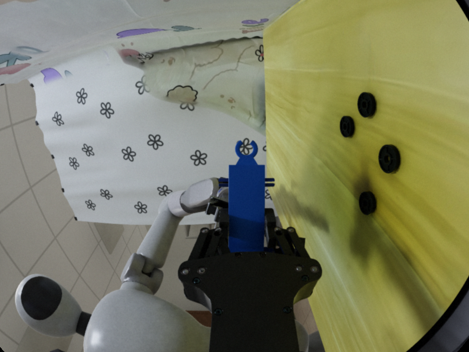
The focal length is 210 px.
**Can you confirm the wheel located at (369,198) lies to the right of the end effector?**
Yes.

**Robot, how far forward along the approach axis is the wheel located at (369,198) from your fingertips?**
About 0.015 m.

